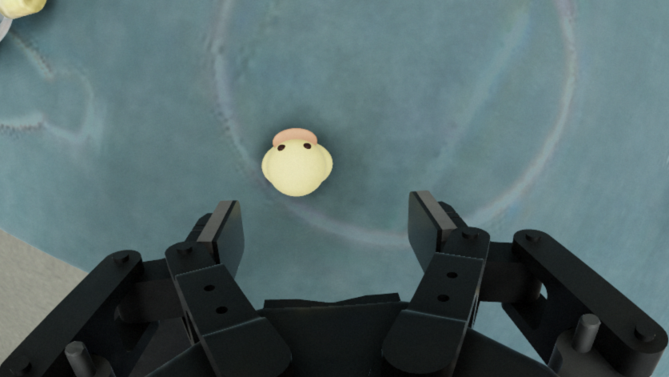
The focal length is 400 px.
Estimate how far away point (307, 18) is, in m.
0.204
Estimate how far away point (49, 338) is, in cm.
6.5
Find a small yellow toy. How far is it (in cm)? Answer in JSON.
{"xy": [288, 154], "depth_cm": 19.0}
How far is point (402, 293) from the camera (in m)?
0.247
